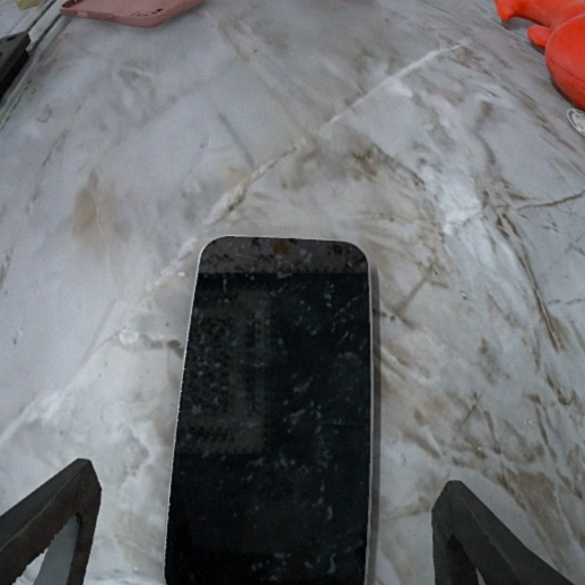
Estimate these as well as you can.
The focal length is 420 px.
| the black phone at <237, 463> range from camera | 13.7 centimetres |
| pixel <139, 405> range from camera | 15.3 centimetres |
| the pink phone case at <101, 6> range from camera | 32.0 centimetres |
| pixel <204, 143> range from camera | 22.0 centimetres |
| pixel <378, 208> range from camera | 20.3 centimetres |
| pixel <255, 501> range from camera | 13.1 centimetres |
